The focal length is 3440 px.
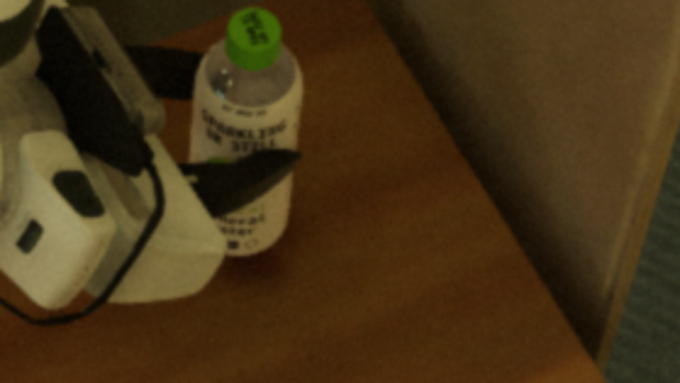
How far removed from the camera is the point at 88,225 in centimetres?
177.9

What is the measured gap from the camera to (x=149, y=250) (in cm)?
180.6

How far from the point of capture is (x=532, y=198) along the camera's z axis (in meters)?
2.11

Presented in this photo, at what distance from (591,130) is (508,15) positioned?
90 millimetres

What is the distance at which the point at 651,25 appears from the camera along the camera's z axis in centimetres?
185.6

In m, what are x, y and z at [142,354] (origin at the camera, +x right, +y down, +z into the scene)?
(-0.115, 0.095, 2.008)

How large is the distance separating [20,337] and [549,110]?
0.34m

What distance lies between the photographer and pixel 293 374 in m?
2.01

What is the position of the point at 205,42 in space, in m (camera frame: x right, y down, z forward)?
(-0.083, -0.092, 2.128)

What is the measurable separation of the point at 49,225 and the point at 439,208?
0.36 meters

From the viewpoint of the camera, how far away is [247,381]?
2.00m

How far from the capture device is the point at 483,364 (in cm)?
202.2

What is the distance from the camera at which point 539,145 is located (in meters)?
2.06

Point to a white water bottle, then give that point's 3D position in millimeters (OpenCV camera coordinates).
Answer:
(252, 110), at (-49, -45, 1902)
